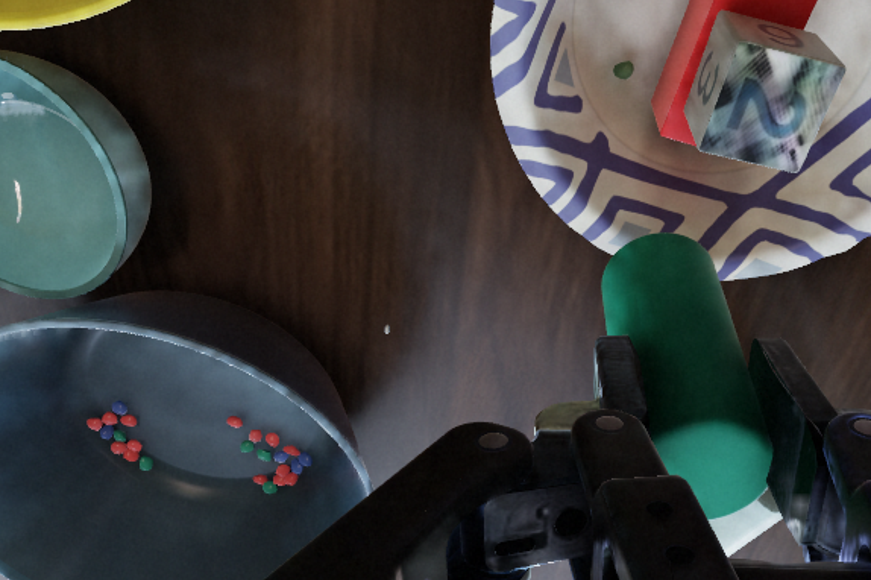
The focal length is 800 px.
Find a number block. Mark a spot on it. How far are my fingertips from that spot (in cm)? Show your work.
Where the fingertips would meet: pixel (685, 377), depth ~ 17.2 cm
Number block: pixel (735, 110), depth ~ 21.2 cm
Ahead = object depth - fingertip depth = 21.2 - 17.2 = 4.0 cm
Right of the fingertips ~ 2.1 cm
Down from the fingertips ~ -7.1 cm
Total distance = sqrt(ahead**2 + right**2 + down**2) = sqrt(4.0**2 + 2.1**2 + (-7.1)**2) = 8.4 cm
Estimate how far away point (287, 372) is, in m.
0.282
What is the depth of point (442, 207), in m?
0.298
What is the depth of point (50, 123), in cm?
27.3
